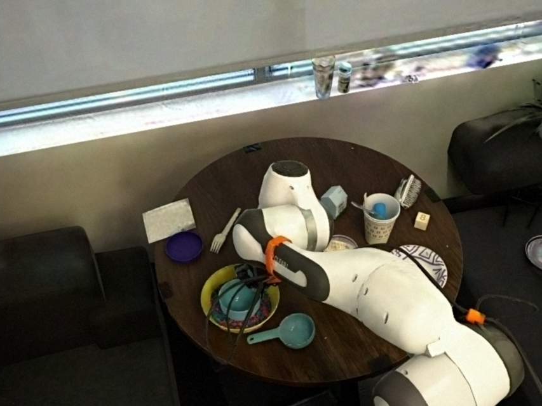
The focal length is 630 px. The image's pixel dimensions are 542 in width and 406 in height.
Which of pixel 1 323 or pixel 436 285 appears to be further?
pixel 1 323

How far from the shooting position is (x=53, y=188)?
7.432ft

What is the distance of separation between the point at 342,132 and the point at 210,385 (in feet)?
3.673

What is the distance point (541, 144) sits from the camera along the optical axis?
2.441m

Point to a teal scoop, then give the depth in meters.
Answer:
(292, 330), 1.412 meters

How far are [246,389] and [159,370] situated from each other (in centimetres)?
47.1

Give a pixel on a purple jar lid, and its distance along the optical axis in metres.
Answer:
(188, 243), 1.587 metres

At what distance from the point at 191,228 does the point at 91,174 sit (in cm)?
79.6

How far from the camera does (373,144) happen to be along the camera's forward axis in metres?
2.521

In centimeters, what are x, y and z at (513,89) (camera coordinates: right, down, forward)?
(96.8, -45.6, 248.8)

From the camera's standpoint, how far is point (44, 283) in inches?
77.10

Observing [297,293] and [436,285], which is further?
[297,293]

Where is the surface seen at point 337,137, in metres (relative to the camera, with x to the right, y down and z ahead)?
(0.257, -0.256, 2.438)

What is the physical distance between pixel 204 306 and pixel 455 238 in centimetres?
65.5

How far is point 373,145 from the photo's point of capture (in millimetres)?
2526

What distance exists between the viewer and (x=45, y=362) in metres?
2.163

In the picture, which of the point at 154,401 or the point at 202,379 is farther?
the point at 202,379

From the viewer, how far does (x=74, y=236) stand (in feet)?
6.710

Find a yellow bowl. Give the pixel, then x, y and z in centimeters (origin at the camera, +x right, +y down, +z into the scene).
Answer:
(230, 270), at (-9.4, 15.7, 146.2)

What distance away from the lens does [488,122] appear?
254.2 cm
